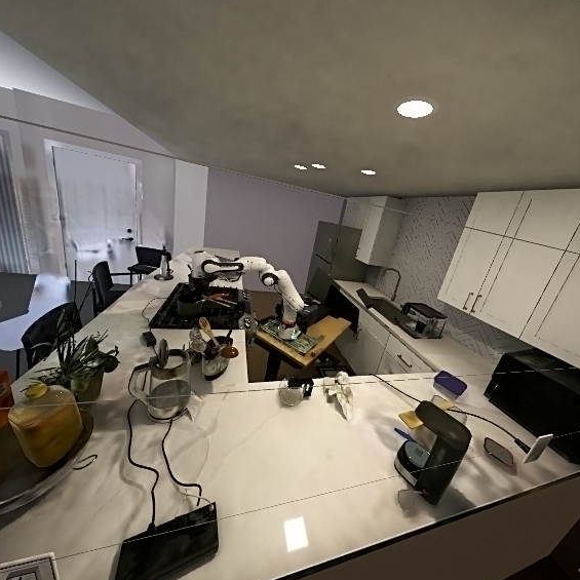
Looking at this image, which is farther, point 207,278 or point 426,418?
point 207,278

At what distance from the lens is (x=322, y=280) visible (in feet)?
8.96

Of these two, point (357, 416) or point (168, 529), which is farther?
point (357, 416)

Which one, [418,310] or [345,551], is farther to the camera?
[418,310]

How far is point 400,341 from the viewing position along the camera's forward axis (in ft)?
6.25

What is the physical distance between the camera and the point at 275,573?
59.2 cm

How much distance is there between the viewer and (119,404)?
949 mm

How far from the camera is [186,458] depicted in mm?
803

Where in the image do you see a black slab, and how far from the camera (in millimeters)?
(148, 558), 575 millimeters

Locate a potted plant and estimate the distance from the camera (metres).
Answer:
(68, 372), 0.814 metres

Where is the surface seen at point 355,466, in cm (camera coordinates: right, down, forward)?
(25.8, 67.5, 84.4)

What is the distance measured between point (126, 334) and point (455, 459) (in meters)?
1.66

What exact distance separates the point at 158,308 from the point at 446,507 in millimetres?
1882

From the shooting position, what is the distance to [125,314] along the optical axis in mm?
1548

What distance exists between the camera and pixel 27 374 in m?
1.02

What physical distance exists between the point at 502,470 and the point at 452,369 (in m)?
0.72

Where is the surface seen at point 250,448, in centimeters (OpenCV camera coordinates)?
(-13.8, 59.8, 85.9)

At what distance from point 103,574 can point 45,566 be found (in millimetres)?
288

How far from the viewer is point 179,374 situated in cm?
86.6
